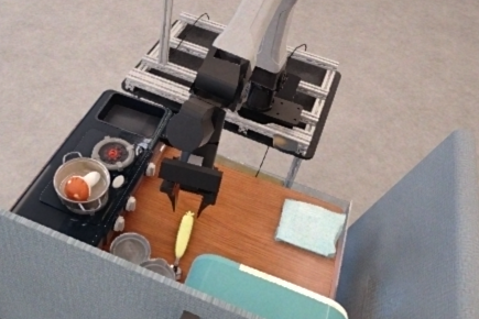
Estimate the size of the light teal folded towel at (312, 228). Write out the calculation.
Physical size ≈ 11.1 cm
Opposite edges: (280, 218), (338, 236)
Size in pixels = √((338 - 280)² + (236 - 218)²) = 61 px
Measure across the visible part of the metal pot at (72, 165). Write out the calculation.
Physical size ≈ 9.9 cm
Opposite edges: (70, 207), (91, 158)
Size in pixels = √((91 - 70)² + (207 - 158)²) = 53 px
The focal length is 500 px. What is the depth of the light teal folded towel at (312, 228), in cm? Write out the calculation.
Depth = focal length × physical size / size in pixels = 500 × 11.1 / 61 = 91.0 cm
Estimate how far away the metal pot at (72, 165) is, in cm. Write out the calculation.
Depth = focal length × physical size / size in pixels = 500 × 9.9 / 53 = 93.4 cm
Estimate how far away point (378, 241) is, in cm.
94.7
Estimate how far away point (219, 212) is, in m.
0.957
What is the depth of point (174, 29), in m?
1.418
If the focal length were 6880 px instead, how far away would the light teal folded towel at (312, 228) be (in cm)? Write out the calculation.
Depth = focal length × physical size / size in pixels = 6880 × 11.1 / 61 = 1251.9 cm
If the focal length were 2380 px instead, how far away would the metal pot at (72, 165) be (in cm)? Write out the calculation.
Depth = focal length × physical size / size in pixels = 2380 × 9.9 / 53 = 444.6 cm
